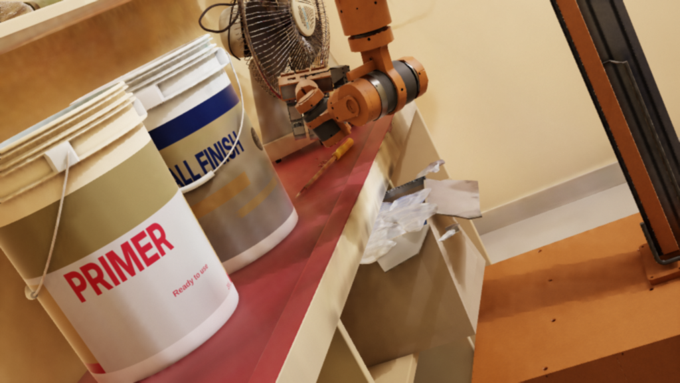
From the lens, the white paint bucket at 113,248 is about 1.21 m away.
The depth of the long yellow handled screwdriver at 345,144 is 1.96 m.
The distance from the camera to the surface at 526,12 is 2.92 m.
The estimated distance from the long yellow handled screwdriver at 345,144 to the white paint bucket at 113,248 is 0.85 m.
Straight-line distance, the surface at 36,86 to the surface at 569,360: 1.19 m.
